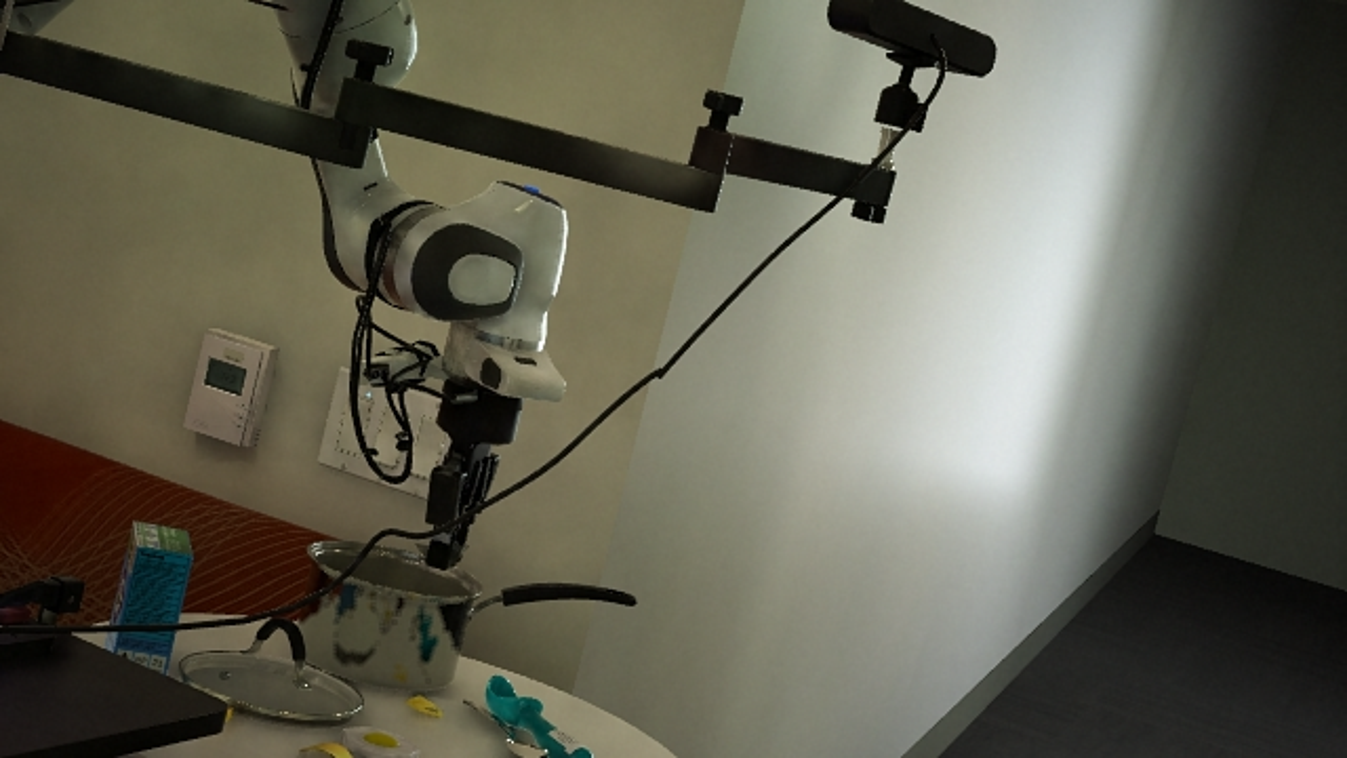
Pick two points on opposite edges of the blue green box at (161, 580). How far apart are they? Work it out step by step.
True size: about 6.1 cm
Edge pixels: (122, 571), (187, 586)
Size in the image = sqrt((187 - 122)^2 + (586 - 571)^2) = 67 px
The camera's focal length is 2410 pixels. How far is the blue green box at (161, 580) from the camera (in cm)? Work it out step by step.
Depth = focal length * true size / size in the image = 2410 * 6.1 / 67 = 219.4 cm
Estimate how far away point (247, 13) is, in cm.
268.5
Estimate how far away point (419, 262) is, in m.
2.088
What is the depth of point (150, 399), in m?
2.746
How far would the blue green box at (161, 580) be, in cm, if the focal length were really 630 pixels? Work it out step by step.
Depth = focal length * true size / size in the image = 630 * 6.1 / 67 = 57.4 cm
